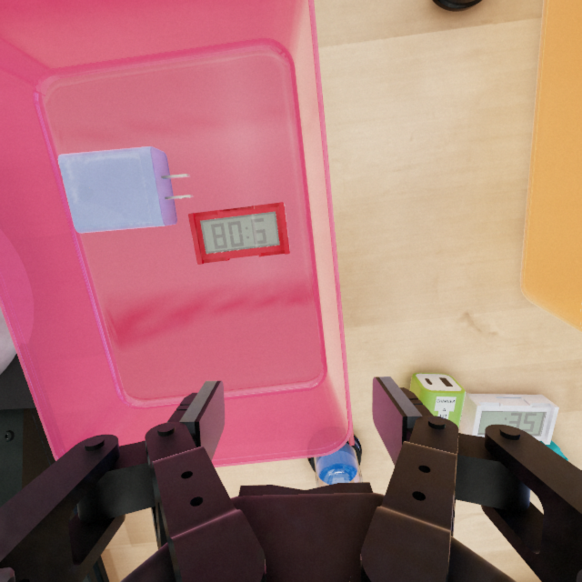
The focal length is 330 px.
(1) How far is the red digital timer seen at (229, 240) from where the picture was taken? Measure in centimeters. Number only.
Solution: 21.9
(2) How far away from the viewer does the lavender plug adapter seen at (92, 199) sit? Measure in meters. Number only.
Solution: 0.200
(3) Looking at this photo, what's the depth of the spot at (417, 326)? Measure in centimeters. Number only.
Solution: 25.3
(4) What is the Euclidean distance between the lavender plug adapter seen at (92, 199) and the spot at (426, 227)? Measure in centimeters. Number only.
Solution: 22.0
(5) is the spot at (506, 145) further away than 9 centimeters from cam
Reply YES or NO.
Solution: YES
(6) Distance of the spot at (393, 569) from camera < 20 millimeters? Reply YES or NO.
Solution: NO
